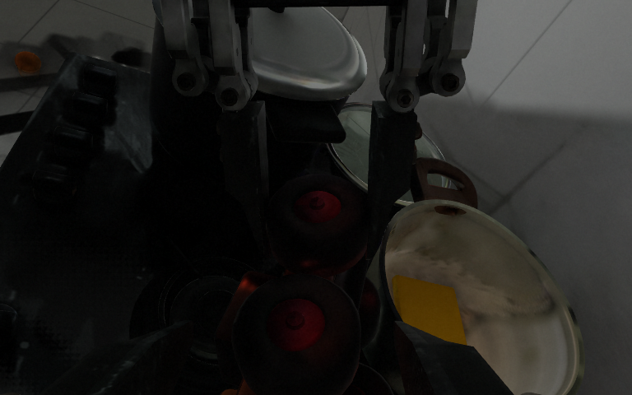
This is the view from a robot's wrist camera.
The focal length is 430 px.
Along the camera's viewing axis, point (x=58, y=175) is 0.421 m out.
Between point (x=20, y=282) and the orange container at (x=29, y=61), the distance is 1.556 m.
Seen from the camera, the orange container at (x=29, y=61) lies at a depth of 1.580 m.
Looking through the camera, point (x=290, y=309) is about 0.133 m away.
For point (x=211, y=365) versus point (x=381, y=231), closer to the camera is point (x=381, y=231).
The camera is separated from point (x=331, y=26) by 0.454 m.
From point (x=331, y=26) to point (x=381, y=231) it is 0.354 m.
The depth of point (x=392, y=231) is 0.411 m.
